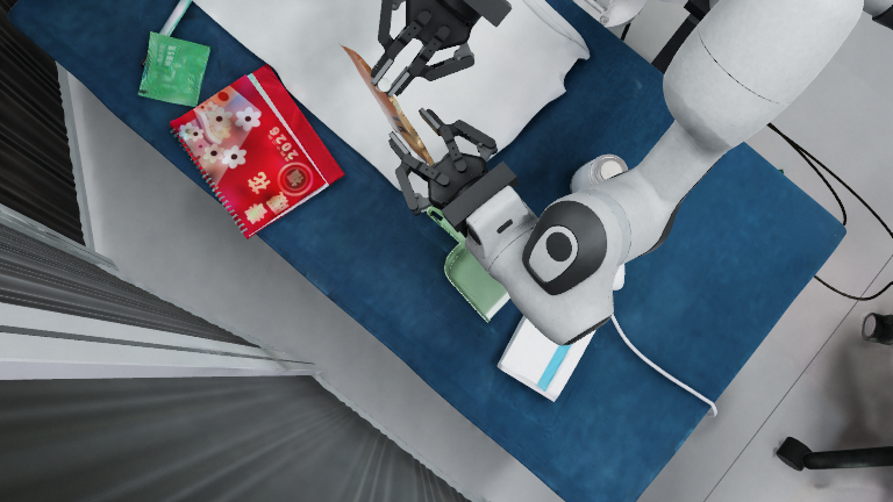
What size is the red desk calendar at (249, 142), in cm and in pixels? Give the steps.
Physical size ≈ 21.1 cm
Opposite edges: (216, 94), (295, 207)
Size in pixels = √((295 - 216)² + (207 - 94)²) = 138 px
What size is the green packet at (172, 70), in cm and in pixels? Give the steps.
Physical size ≈ 9.5 cm
Opposite edges: (165, 100), (180, 39)
Size in pixels = √((180 - 165)² + (100 - 39)²) = 63 px
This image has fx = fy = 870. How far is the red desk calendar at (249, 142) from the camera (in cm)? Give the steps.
Distance = focal length · physical size / size in pixels = 870 · 21.1 / 138 = 133.0 cm
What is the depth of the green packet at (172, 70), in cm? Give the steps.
Distance = focal length · physical size / size in pixels = 870 · 9.5 / 63 = 131.2 cm
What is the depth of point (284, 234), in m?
1.286
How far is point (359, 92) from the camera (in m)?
1.321
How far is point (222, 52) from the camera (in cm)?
132.6
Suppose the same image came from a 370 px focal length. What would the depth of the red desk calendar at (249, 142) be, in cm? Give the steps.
Distance = focal length · physical size / size in pixels = 370 · 21.1 / 138 = 56.6 cm
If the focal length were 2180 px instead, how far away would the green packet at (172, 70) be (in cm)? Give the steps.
Distance = focal length · physical size / size in pixels = 2180 · 9.5 / 63 = 328.7 cm
